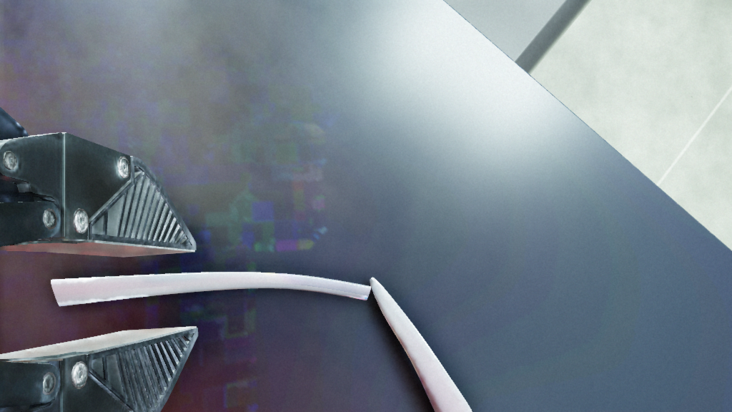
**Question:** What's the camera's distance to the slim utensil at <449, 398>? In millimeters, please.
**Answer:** 206 mm

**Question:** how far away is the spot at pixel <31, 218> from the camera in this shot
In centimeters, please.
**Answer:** 11.7 cm

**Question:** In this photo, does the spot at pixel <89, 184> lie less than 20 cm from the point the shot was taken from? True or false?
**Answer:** true

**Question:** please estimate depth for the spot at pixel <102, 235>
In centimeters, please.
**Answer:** 14.1 cm

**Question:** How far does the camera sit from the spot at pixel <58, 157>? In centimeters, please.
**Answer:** 12.6 cm

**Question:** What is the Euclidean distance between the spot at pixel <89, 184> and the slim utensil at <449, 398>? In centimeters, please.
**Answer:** 14.0 cm

